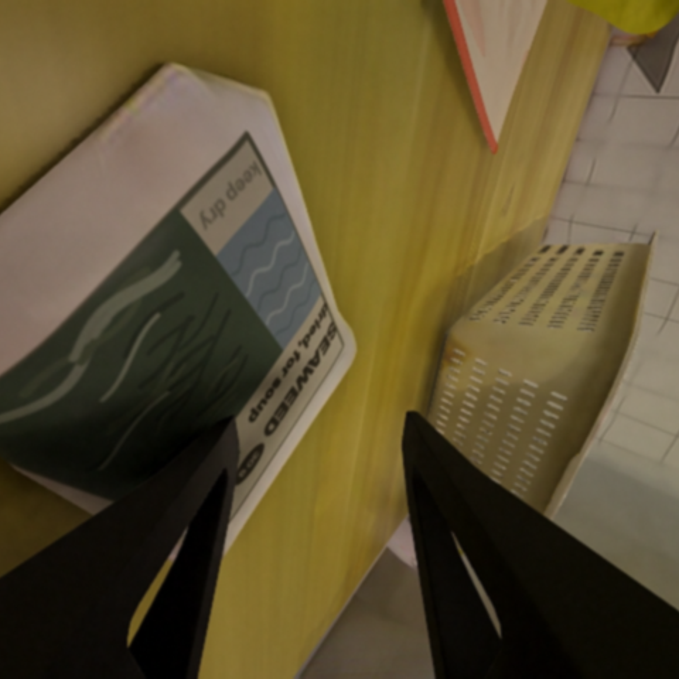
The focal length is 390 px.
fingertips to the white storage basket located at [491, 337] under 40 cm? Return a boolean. true
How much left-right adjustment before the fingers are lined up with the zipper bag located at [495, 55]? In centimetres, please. right: 8.2 cm
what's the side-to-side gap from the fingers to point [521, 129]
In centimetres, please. right: 13.6 cm
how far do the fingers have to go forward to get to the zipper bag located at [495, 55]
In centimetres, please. 14.5 cm
